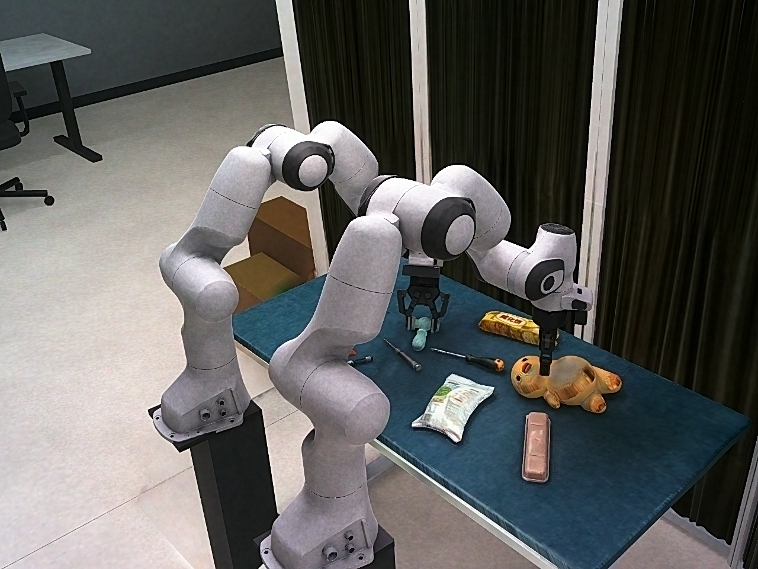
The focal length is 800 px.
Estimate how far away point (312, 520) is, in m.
1.403
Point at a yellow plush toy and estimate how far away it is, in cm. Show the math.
Location: (584, 377)
Edges: (511, 375), (619, 388)
Span in the image = √((619 - 511)² + (388 - 375)²) = 109 px
Actual span ≈ 24.6 cm
Distance = focal length · actual span / span in the image = 800 · 24.6 / 109 = 180.6 cm
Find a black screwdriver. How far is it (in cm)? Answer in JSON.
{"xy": [492, 361], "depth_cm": 192.0}
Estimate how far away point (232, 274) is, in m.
3.251
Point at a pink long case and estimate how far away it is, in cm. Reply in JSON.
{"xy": [539, 472], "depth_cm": 159.6}
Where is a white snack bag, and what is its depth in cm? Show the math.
Location: (459, 408)
Edges: (434, 394), (468, 417)
Span in the image = √((468 - 434)² + (417 - 394)²) = 41 px
Actual span ≈ 9.3 cm
Distance = focal length · actual span / span in the image = 800 · 9.3 / 41 = 181.5 cm
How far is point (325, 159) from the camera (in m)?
1.629
